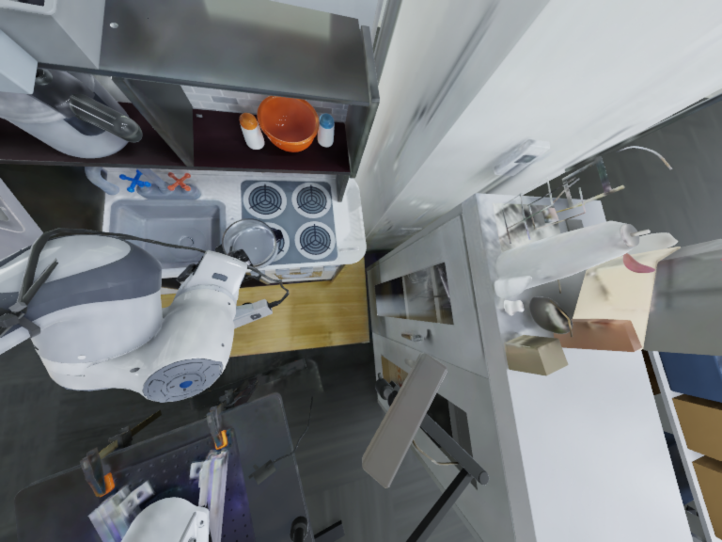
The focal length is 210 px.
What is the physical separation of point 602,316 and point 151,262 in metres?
0.835

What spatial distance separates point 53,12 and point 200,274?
268mm

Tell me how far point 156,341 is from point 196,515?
1.863 feet

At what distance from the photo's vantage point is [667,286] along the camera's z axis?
41.6 cm

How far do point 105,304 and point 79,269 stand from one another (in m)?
0.037

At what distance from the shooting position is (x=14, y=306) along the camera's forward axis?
145mm

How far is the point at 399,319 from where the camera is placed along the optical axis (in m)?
1.003

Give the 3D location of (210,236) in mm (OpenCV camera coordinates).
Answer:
(-450, -102, 622)

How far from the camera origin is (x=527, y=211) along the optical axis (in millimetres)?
551

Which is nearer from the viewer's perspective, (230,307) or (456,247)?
(230,307)

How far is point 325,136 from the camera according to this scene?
1.380ft

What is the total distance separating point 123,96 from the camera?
368mm

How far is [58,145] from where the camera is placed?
311 mm

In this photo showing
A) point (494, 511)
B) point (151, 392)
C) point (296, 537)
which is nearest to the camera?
point (151, 392)

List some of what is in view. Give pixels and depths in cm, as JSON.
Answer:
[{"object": "cabinet door", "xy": [418, 299], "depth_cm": 82.0}, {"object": "dark oval container", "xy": [547, 309], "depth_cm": 45.6}, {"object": "orange bowl", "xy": [277, 120], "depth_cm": 41.7}]

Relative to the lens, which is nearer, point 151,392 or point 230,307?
point 151,392

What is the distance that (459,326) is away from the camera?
0.598 m

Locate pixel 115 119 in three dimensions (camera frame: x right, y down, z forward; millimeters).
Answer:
(-327, -201, 277)
